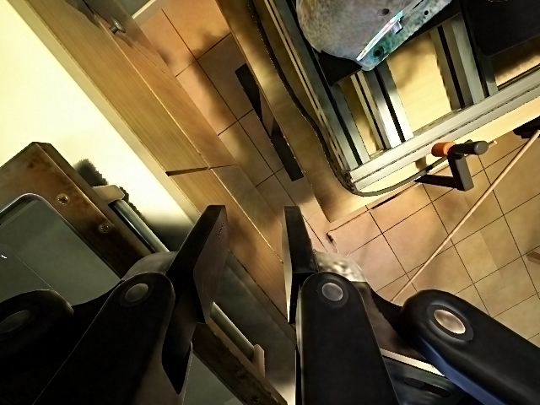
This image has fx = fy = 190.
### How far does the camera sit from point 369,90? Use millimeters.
309 mm

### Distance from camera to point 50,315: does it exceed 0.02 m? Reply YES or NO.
YES

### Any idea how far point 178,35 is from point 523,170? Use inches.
84.6 in

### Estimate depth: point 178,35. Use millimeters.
981 mm

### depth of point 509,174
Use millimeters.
1199 mm

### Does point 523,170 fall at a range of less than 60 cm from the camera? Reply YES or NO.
NO

